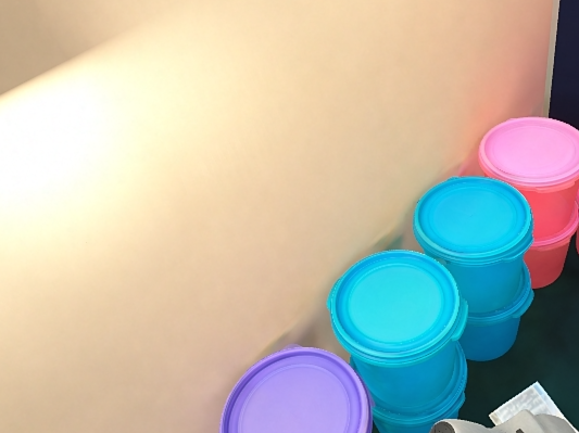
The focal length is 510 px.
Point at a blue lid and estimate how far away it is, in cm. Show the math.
Pixel: (423, 314)
Endpoints: (330, 306), (461, 306)
Size in the image = 461 - 330 = 131 px
Real size ≈ 20.6 cm
Distance = focal length * real size / size in the image = 510 * 20.6 / 131 = 80.2 cm
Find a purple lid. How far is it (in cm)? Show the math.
Pixel: (272, 415)
Endpoints: (221, 413), (370, 413)
Size in the image = 370 - 221 = 149 px
Real size ≈ 20.8 cm
Distance = focal length * real size / size in the image = 510 * 20.8 / 149 = 71.2 cm
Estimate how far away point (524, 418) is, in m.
0.80
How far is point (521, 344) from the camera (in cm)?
110.4
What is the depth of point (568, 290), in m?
1.18
